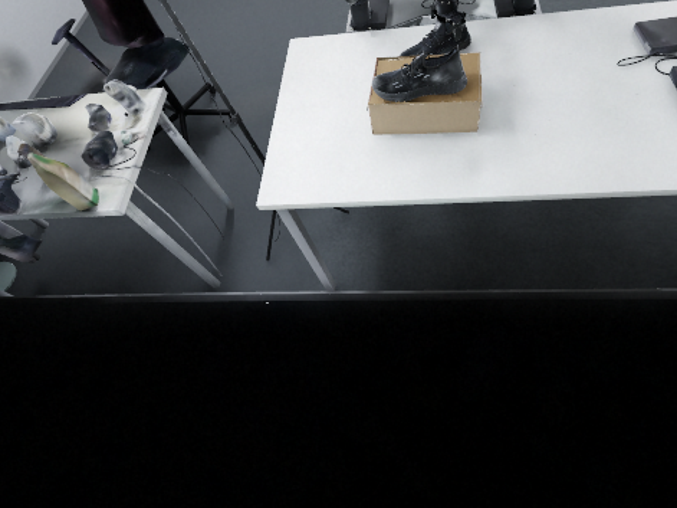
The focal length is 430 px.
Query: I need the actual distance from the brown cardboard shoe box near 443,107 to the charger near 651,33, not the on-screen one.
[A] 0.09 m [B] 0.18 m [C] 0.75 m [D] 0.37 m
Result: C
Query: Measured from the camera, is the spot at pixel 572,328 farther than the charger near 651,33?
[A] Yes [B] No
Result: A
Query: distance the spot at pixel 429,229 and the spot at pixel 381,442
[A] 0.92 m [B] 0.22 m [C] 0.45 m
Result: A
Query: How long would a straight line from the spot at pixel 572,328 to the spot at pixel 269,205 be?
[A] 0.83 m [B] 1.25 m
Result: B
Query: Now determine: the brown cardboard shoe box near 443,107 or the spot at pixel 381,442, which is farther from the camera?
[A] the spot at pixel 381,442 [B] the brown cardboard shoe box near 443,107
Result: A
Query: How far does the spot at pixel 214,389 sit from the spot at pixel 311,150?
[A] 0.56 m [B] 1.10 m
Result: B
